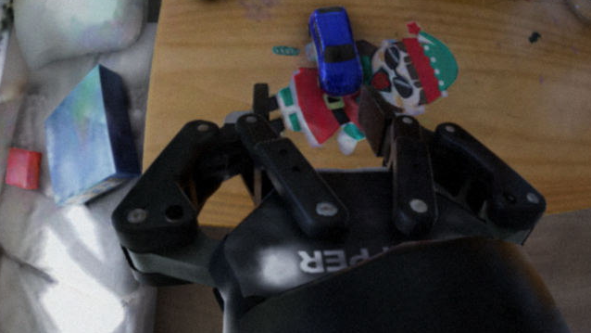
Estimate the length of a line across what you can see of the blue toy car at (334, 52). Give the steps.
Real size ≈ 2.9 cm
Edge pixels: (315, 56), (356, 48)
Size in pixels = sqrt((356 - 315)^2 + (56 - 48)^2) = 42 px
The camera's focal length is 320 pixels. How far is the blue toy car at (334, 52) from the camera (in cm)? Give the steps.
Distance from the camera = focal length * real size / size in pixels = 320 * 2.9 / 42 = 22.1 cm
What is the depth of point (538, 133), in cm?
21.7
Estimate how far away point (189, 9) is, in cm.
25.7
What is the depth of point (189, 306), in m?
1.108
